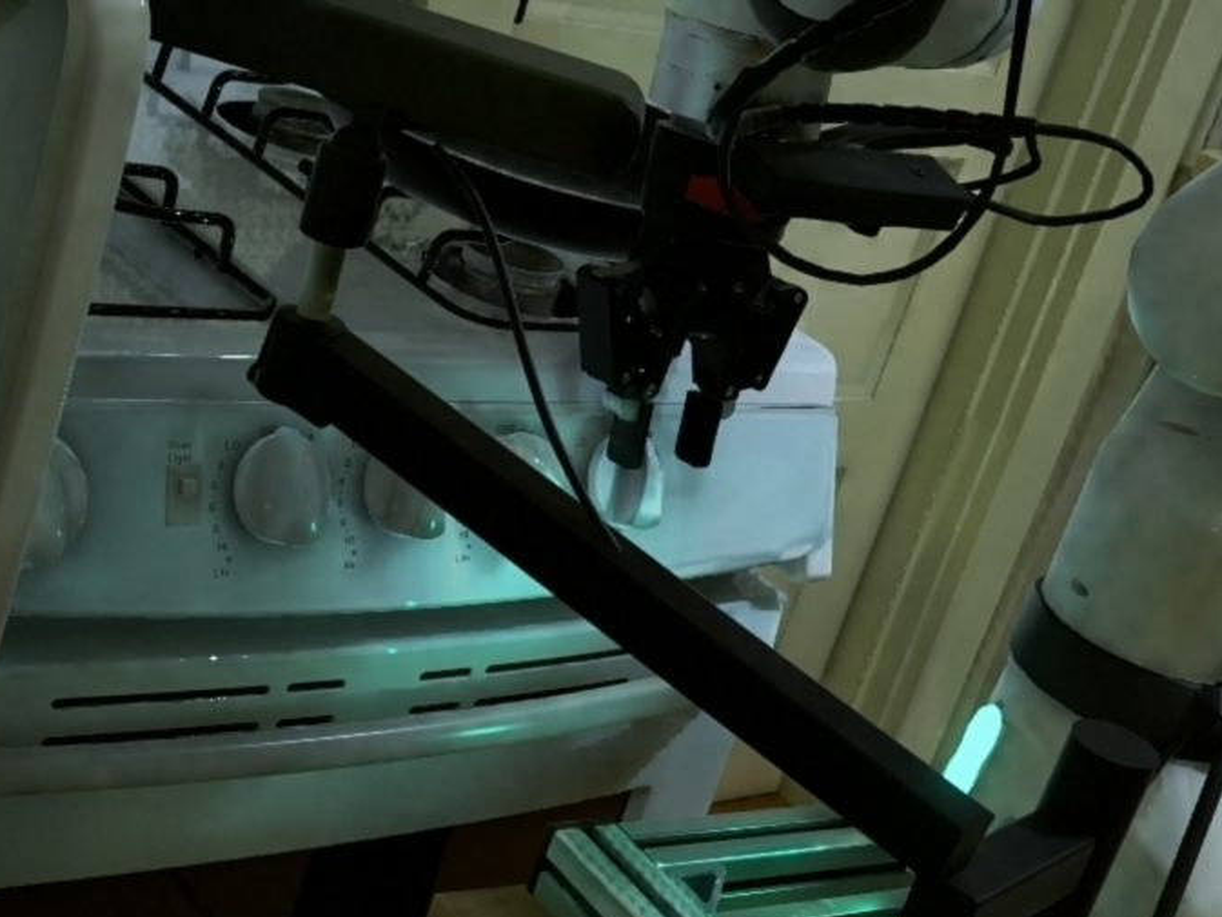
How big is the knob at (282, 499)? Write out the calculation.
True size: about 5.5 cm
Edges: (282, 427), (282, 544)
Apparent size = 544 - 427 = 117 px
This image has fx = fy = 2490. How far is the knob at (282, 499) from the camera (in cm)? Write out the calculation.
Distance = focal length * true size / apparent size = 2490 * 5.5 / 117 = 117.1 cm
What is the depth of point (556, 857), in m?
1.16
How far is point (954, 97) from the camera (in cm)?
253.0
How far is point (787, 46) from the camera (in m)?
1.03
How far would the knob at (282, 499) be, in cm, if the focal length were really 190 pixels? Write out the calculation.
Distance = focal length * true size / apparent size = 190 * 5.5 / 117 = 8.9 cm
